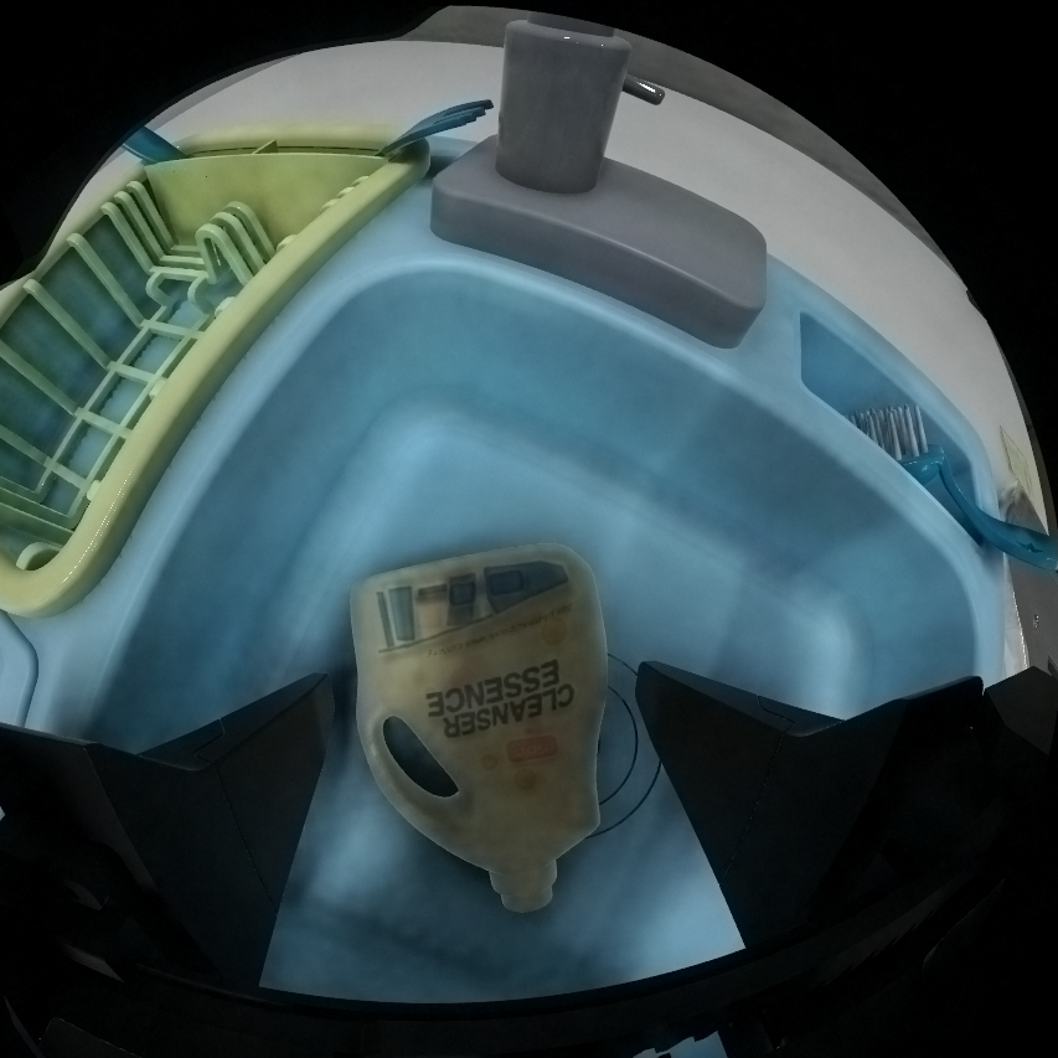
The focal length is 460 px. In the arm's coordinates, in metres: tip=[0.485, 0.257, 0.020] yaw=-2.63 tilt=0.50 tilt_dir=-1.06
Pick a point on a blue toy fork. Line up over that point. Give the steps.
Blue toy fork: pixel (462, 111)
Spot straight below the gripper: (483, 690)
Error right in the picture ≈ -0.002 m
Error up in the picture ≈ 0.147 m
Picture right, in the arm's axes = (cos(yaw), sin(yaw)) = (cos(-2.63), sin(-2.63)) = (-0.872, -0.490)
Picture up, in the arm's axes = (-sin(yaw), cos(yaw)) = (0.490, -0.872)
Move = error right × picture right + error up × picture up = -0.002 × (-0.872, -0.490) + 0.147 × (0.490, -0.872) = (0.074, -0.127) m
Target = tip + move = (0.485, 0.257) + (0.074, -0.127) = (0.559, 0.130) m
Length of the move = √(0.074² + (-0.127)²) = 0.147 m
Lined up before the move (within 0.02 m)? 0.147 ≥ 0.02, so no
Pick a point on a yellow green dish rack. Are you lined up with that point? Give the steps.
Yellow green dish rack: pixel (237, 192)
Spot straight below the gripper: (483, 690)
Error right in the picture ≈ -0.085 m
Error up in the picture ≈ 0.170 m
Picture right, in the arm's axes = (cos(yaw), sin(yaw)) = (cos(-2.63), sin(-2.63)) = (-0.872, -0.490)
Picture up, in the arm's axes = (-sin(yaw), cos(yaw)) = (0.490, -0.872)
Move = error right × picture right + error up × picture up = -0.085 × (-0.872, -0.490) + 0.170 × (0.490, -0.872) = (0.157, -0.107) m
Target = tip + move = (0.485, 0.257) + (0.157, -0.107) = (0.642, 0.150) m
Length of the move = √(0.157² + (-0.107)²) = 0.190 m
Lined up (within 0.02 m)? 0.190 ≥ 0.02, so no
